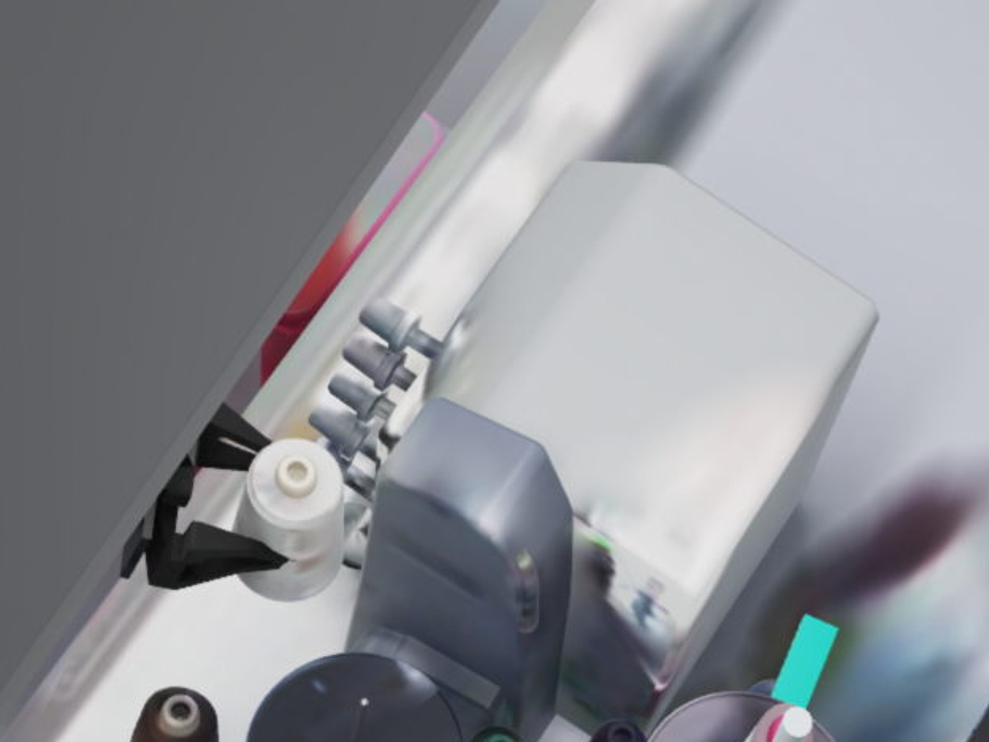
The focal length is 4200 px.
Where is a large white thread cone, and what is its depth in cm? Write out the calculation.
Position in the image: (297, 520)
Edges: (234, 520), (343, 520)
Span in pixels = 343 − 234 = 109 px
Actual span ≈ 6.9 cm
Distance from the camera = focal length × actual span ÷ span in pixels = 4200 × 6.9 ÷ 109 = 265.9 cm
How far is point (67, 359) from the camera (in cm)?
145.8
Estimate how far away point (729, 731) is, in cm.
270.1
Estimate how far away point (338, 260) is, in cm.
353.5
